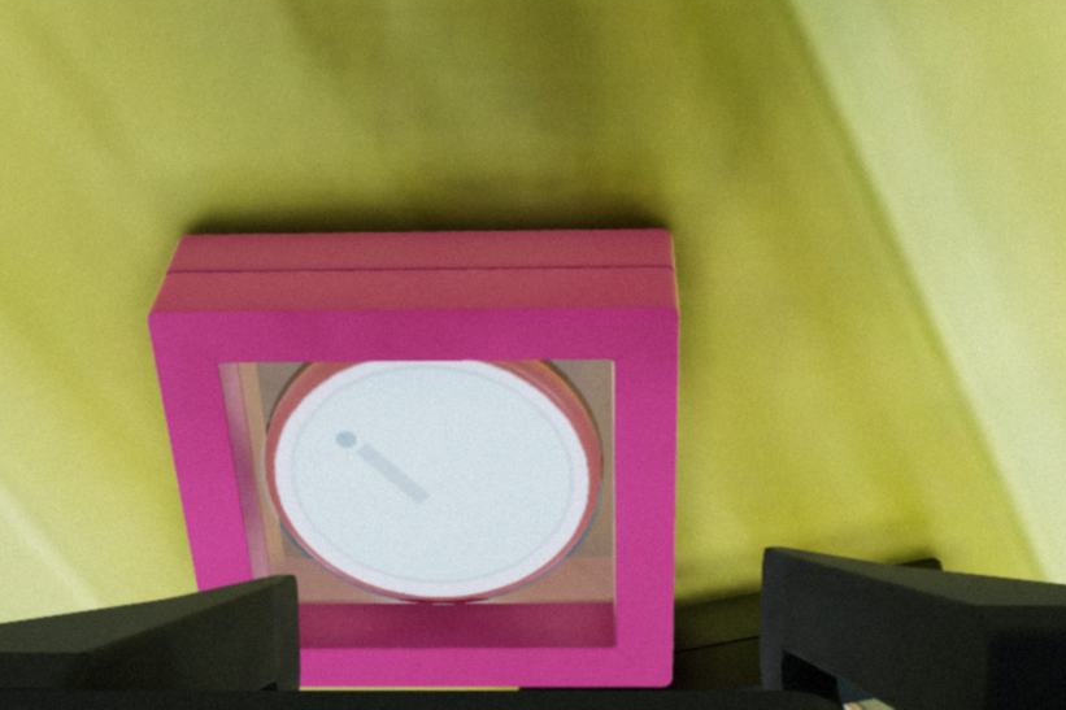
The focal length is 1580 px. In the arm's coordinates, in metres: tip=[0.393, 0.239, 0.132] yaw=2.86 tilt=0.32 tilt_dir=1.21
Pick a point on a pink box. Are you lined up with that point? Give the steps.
Pink box: pixel (545, 349)
Spot straight below the gripper: (538, 400)
Offset right in the image ≈ 0.001 m
Offset up in the image ≈ 0.014 m
Image right, in the arm's axes = (cos(yaw), sin(yaw)) = (cos(2.86), sin(2.86)) = (-0.961, 0.278)
Image up, in the arm's axes = (-sin(yaw), cos(yaw)) = (-0.278, -0.961)
Move = offset right · image right + offset up · image up = 0.001 · (-0.961, 0.278) + 0.014 · (-0.278, -0.961) = (-0.005, -0.013) m
Goal = tip + move = (0.393, 0.239) + (-0.005, -0.013) = (0.388, 0.226) m
Distance to move = √((-0.005)² + (-0.013)²) = 0.014 m
Lined up (within 0.02 m)? 0.014 < 0.02, so yes
